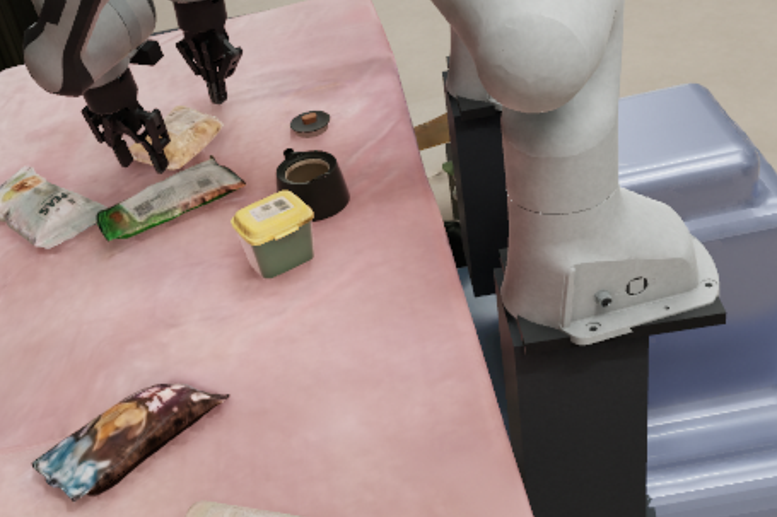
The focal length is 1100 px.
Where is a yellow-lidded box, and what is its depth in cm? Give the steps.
Location: (284, 236)
Endpoints: (244, 249), (313, 216)
Size in the image = sqrt((313 - 244)**2 + (249 - 216)**2) = 76 px
True size ~ 9.6 cm
Distance from the camera = focal length * true size / size in the image = 1100 * 9.6 / 76 = 138.9 cm
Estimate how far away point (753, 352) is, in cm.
145.3
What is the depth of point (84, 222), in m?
1.548
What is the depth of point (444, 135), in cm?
244.6
